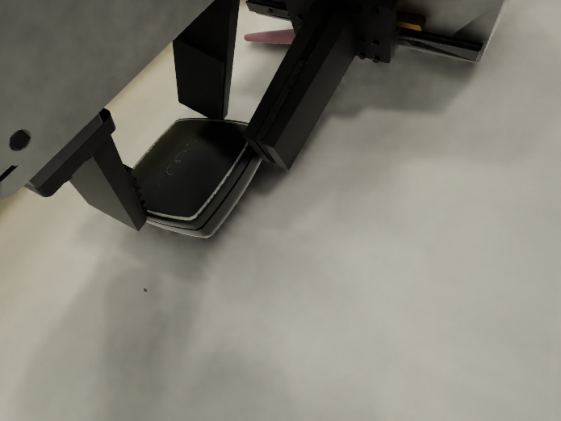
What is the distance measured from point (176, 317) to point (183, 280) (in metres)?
0.018

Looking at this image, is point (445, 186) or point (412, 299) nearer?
point (412, 299)

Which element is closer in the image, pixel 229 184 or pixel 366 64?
pixel 229 184

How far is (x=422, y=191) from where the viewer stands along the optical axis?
151 millimetres

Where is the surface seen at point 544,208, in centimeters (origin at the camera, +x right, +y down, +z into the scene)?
(10.1, -0.1, 13.1)

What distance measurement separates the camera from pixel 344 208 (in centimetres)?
15.8

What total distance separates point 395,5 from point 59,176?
0.505 feet

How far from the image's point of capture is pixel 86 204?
0.217 m

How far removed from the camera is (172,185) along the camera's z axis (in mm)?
167

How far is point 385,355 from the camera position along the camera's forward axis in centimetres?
11.8

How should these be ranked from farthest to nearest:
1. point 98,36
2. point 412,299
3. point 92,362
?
point 92,362
point 412,299
point 98,36

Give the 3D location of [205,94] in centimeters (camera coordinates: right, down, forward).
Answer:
(-4.1, -6.2, 18.1)

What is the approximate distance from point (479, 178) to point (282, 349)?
109 mm

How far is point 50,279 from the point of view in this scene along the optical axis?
0.609ft

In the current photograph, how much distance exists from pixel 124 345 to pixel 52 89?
12.0 centimetres

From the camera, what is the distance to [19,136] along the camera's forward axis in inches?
2.49

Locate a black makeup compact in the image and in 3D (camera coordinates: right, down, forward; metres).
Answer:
(192, 188), at (-0.042, -0.011, 0.162)

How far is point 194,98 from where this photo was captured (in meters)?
0.188
